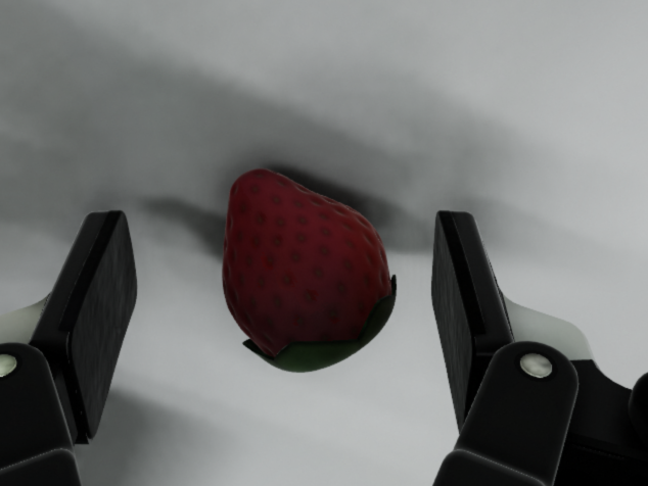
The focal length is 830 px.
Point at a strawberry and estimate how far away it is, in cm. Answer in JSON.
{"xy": [282, 233], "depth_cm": 14.5}
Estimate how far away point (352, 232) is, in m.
0.15
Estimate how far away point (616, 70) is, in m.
0.14
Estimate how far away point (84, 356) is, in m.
0.13
